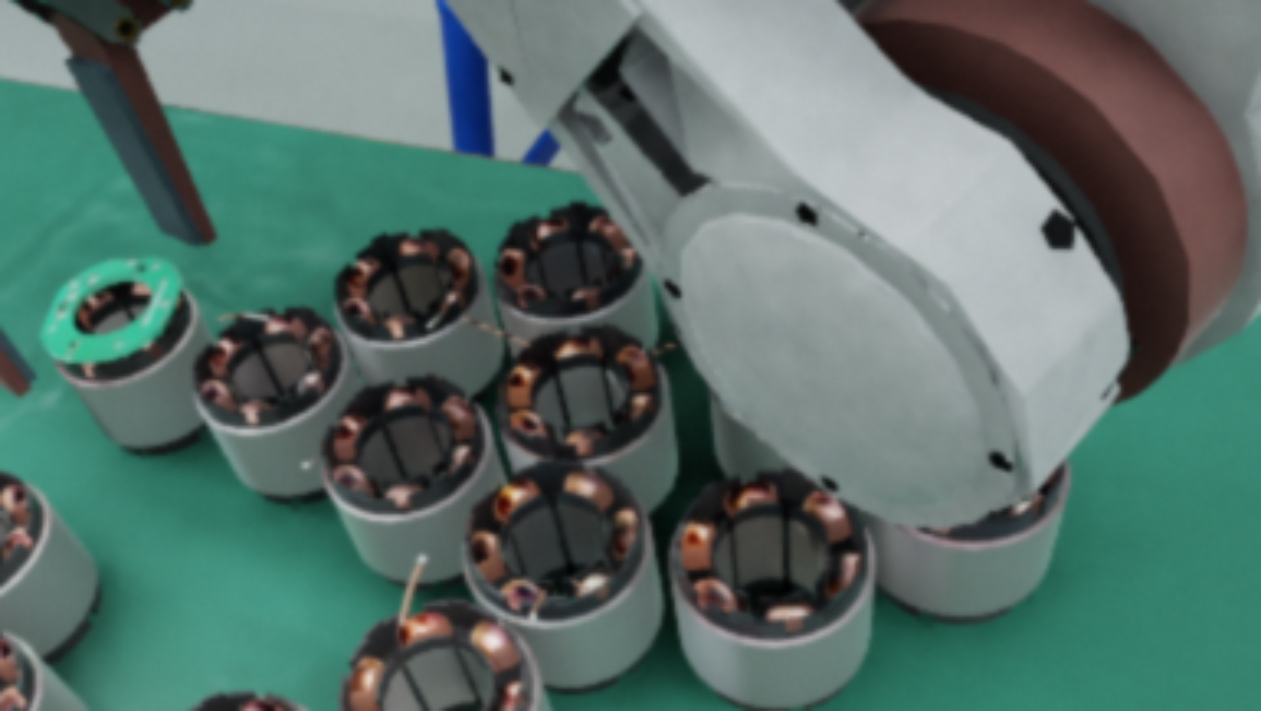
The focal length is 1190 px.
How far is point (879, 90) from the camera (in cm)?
14.8
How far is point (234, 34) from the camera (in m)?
2.06
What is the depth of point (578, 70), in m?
0.16
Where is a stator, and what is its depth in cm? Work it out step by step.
Position in the image: (728, 532)
Opposite edges: (672, 591), (874, 591)
Size in pixels = 874 - 672 = 202 px
Actual size ≈ 4.3 cm
Distance from the camera = focal length × actual size / size in pixels = 1190 × 4.3 / 202 = 25.3 cm
